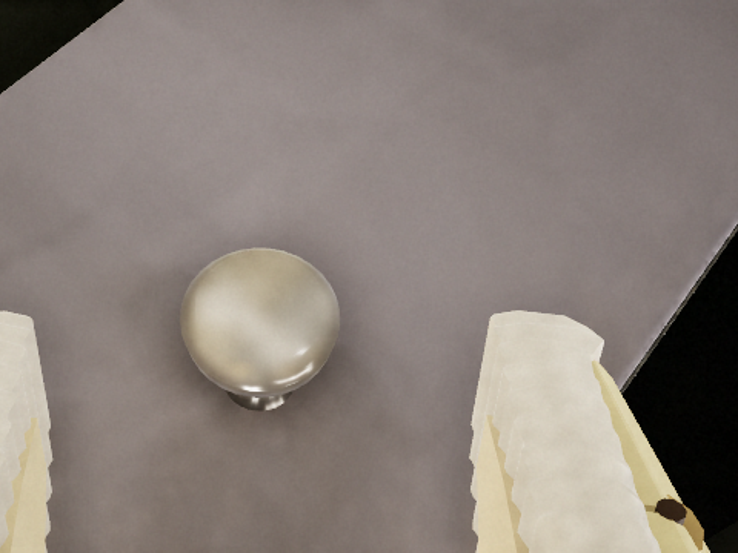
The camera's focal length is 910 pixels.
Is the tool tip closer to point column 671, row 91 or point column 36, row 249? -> Point column 36, row 249
